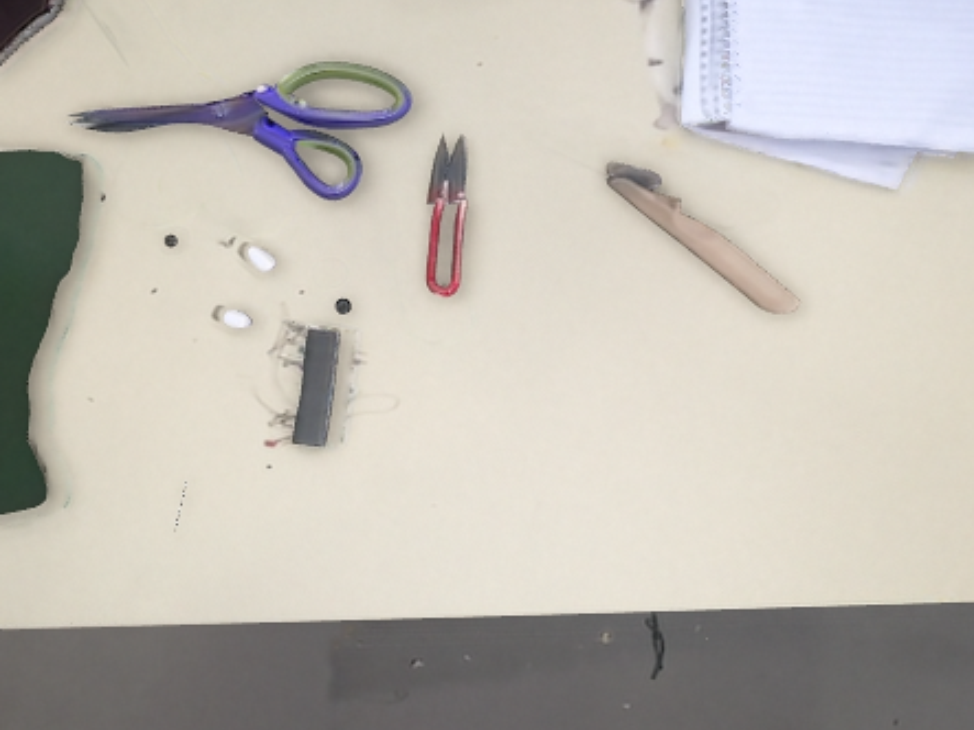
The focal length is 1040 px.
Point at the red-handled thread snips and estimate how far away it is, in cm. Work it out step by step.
Position in the image: (451, 185)
Endpoints: (447, 150), (447, 296)
Apparent span = 296 - 150 = 146 px
Actual span ≈ 9.7 cm
Distance from the camera = focal length * actual span / apparent span = 1040 * 9.7 / 146 = 69.1 cm
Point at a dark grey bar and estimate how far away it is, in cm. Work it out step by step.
Position in the image: (319, 359)
Endpoints: (306, 445), (323, 329)
Apparent span = sqrt((323 - 306)^2 + (445 - 329)^2) = 117 px
Actual span ≈ 7.4 cm
Distance from the camera = focal length * actual span / apparent span = 1040 * 7.4 / 117 = 65.8 cm
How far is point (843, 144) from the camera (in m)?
0.714
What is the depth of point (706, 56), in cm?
69.0
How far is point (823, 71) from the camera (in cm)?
70.3
